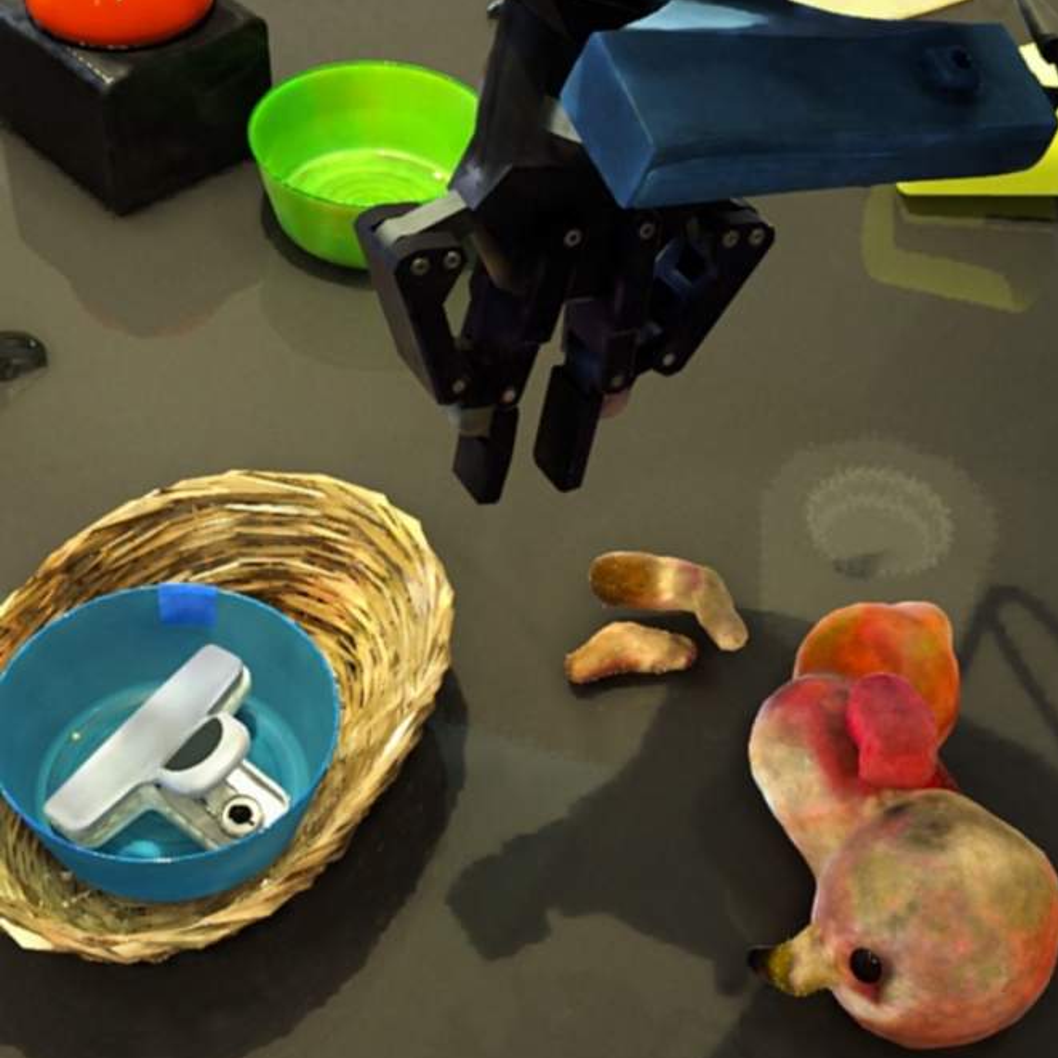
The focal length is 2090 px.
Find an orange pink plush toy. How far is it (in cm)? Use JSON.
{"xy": [919, 889], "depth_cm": 68.6}
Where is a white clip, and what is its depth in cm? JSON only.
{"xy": [204, 751], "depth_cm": 70.8}
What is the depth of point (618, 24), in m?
0.552
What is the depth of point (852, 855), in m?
0.708
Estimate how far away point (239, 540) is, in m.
0.822
